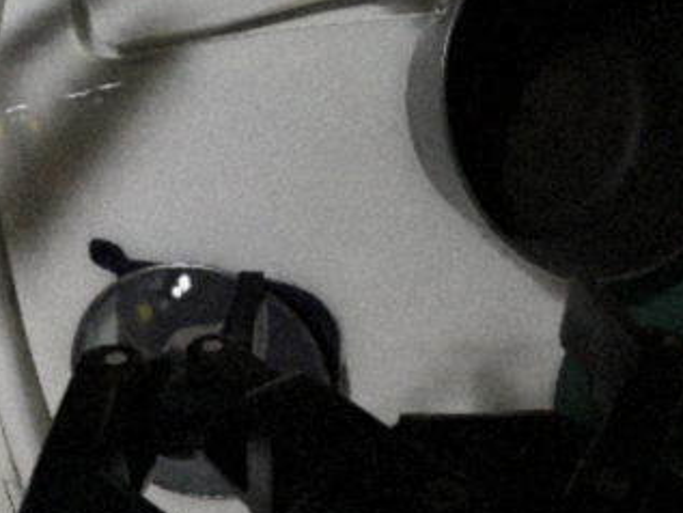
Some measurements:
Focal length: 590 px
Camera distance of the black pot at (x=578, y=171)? Approx. 15.3 inches
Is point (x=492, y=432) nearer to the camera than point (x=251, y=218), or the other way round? Point (x=492, y=432)
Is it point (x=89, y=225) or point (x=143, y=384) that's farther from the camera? Point (x=89, y=225)
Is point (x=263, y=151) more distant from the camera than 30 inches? No
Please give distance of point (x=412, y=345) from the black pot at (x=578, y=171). Approx. 6.7 inches
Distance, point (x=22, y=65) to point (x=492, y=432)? Approx. 16.0 inches
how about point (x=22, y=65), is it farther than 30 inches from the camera No
